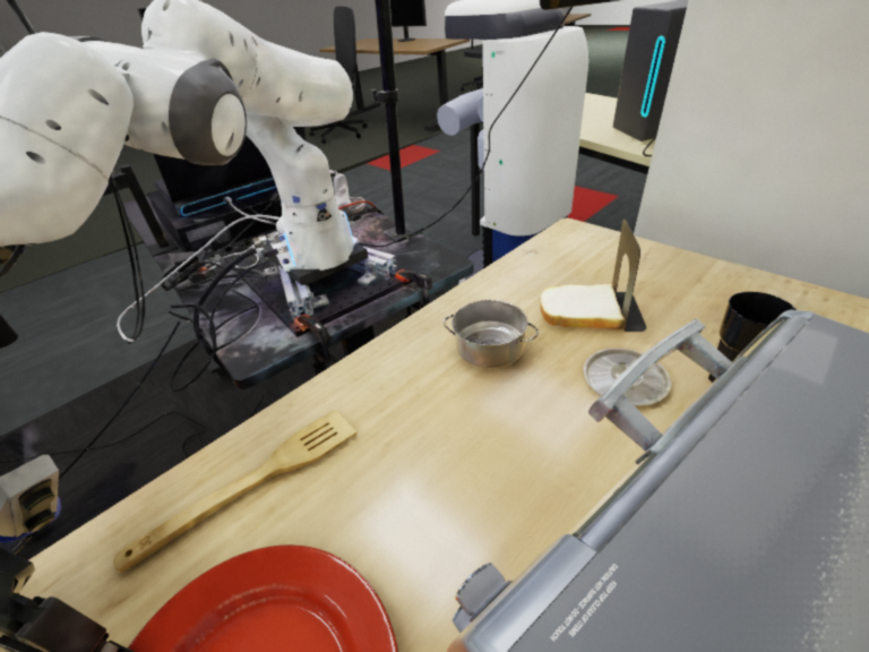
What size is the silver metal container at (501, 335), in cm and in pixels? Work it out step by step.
True size ~ 12.6 cm
Edges: (458, 354), (522, 311)
Apparent size = sqrt((522 - 458)**2 + (354 - 311)**2) = 77 px
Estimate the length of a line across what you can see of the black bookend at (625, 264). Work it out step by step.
True size ~ 18.7 cm
Edges: (622, 220), (631, 331)
Apparent size = sqrt((631 - 622)**2 + (331 - 220)**2) = 111 px
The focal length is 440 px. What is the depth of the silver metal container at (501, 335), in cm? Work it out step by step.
Depth = focal length * true size / apparent size = 440 * 12.6 / 77 = 72.0 cm
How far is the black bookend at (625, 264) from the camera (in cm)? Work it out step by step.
Depth = focal length * true size / apparent size = 440 * 18.7 / 111 = 74.1 cm
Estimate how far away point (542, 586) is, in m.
0.217
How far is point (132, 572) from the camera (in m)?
0.486
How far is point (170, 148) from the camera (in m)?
0.499
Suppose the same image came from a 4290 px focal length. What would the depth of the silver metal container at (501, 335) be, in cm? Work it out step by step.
Depth = focal length * true size / apparent size = 4290 * 12.6 / 77 = 702.0 cm
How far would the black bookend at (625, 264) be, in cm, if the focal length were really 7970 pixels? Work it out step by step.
Depth = focal length * true size / apparent size = 7970 * 18.7 / 111 = 1342.7 cm
